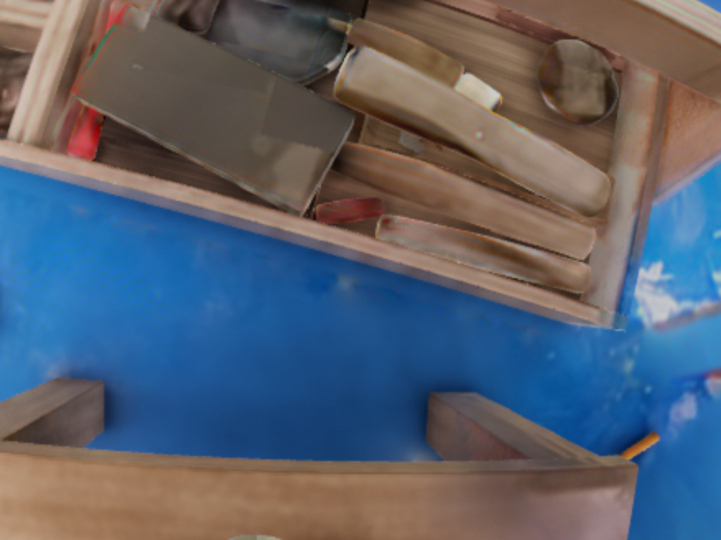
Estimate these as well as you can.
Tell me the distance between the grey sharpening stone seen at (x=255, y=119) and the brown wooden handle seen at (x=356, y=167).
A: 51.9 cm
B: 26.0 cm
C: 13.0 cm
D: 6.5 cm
D
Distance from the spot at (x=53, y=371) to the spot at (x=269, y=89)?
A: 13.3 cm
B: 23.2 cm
B
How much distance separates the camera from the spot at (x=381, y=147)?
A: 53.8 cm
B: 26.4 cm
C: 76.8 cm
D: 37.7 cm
D
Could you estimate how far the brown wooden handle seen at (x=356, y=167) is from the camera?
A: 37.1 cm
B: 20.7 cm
A
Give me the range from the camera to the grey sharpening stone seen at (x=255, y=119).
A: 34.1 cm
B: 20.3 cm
A
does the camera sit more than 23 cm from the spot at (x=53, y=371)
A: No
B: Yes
B
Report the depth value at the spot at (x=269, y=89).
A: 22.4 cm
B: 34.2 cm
B
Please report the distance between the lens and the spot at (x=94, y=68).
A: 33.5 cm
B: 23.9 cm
A
